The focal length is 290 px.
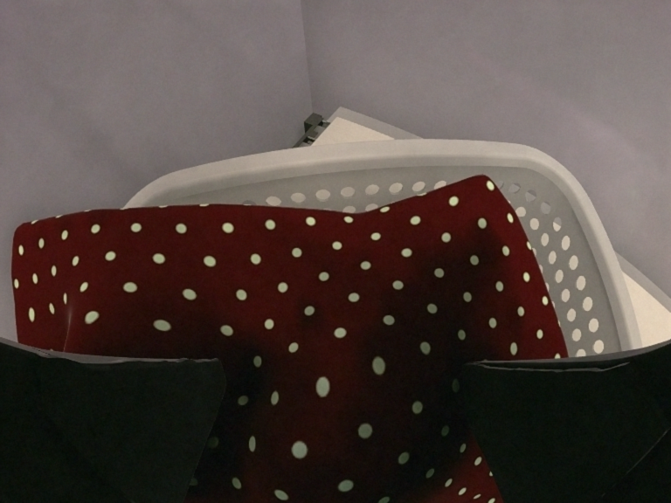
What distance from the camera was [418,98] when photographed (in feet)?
0.80

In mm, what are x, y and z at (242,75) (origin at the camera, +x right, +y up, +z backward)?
(-77, 145, -203)

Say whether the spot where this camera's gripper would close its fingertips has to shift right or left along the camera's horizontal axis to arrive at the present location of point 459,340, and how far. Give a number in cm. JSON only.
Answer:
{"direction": "right", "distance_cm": 3.9}

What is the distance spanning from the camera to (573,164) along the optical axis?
0.20 m

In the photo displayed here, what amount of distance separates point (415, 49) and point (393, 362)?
242 millimetres

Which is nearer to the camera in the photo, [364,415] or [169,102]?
[364,415]

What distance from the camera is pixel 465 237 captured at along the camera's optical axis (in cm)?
10.4

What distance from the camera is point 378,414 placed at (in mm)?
66

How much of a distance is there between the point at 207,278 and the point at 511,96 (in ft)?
0.82

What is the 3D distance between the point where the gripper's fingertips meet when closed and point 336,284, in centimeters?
3.0

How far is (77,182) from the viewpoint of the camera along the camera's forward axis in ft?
0.40

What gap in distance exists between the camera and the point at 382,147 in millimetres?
133

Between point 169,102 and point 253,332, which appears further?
point 169,102

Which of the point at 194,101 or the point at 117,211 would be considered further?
the point at 194,101

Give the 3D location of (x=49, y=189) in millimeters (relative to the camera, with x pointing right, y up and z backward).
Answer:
(-158, 35, -104)

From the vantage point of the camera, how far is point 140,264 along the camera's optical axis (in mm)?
86

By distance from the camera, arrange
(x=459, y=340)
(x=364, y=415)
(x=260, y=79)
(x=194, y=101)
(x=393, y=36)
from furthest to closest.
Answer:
(x=260, y=79) → (x=393, y=36) → (x=194, y=101) → (x=459, y=340) → (x=364, y=415)

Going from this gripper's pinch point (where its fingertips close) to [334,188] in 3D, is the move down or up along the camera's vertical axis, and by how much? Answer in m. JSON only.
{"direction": "up", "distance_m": 0.066}

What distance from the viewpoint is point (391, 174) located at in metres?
0.14

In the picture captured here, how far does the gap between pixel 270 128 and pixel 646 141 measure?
0.35 metres

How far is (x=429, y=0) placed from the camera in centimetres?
15.5

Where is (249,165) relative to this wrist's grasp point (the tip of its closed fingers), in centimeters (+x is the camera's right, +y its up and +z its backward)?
(-4.3, 7.4, -4.4)

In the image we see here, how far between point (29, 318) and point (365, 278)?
14.7 centimetres

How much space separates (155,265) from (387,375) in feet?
0.28

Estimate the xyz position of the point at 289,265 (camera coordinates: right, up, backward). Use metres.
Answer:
(-0.018, -0.005, -0.111)

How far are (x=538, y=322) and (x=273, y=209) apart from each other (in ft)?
0.39

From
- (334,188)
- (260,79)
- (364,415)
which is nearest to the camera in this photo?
(364,415)
